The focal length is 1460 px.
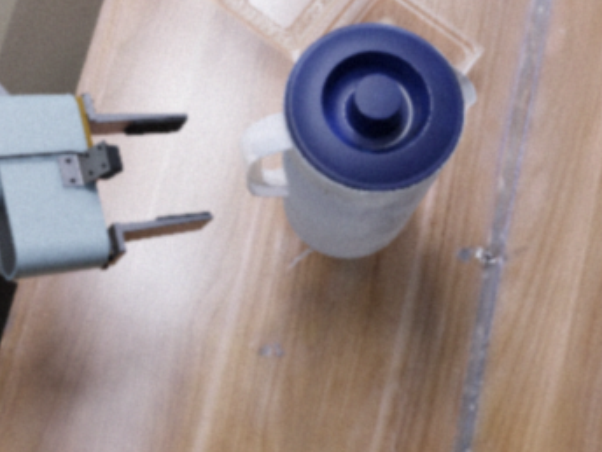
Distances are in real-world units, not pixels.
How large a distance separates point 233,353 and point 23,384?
0.697 feet

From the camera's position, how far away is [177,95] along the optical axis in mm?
1570

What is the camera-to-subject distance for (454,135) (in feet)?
4.243

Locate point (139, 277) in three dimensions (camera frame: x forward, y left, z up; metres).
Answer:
(1.507, 0.166, -0.054)

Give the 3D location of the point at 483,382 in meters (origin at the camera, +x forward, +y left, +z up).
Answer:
(1.500, -0.189, -0.162)

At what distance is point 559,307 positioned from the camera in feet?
5.020

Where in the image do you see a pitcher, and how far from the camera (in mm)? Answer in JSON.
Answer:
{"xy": [322, 218], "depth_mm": 1395}

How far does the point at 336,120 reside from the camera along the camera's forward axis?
1.307 m

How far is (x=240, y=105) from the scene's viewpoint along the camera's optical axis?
61.88 inches

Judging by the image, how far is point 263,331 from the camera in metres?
1.500

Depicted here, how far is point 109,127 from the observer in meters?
1.301

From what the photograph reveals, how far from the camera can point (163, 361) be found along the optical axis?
1483 millimetres
